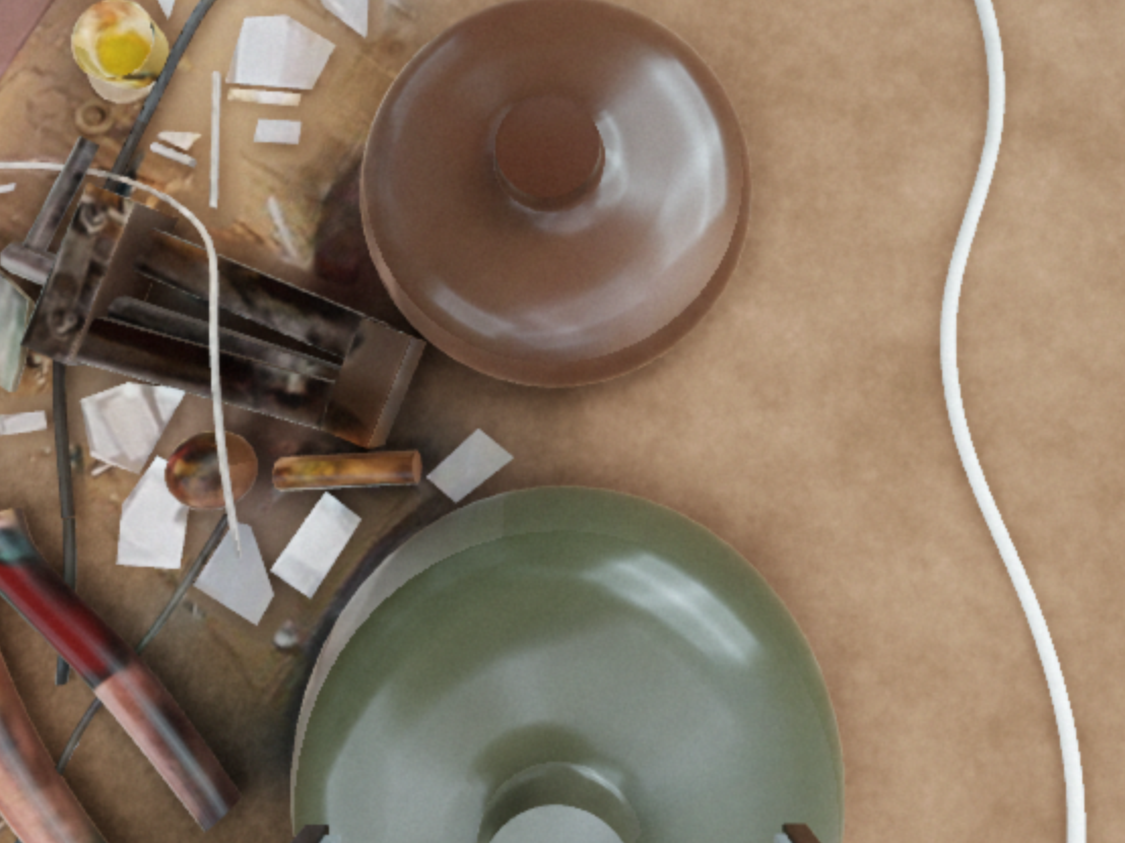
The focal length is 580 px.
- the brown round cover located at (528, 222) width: 13 cm
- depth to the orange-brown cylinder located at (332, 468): 20 cm
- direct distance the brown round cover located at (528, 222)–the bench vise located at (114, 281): 15 cm
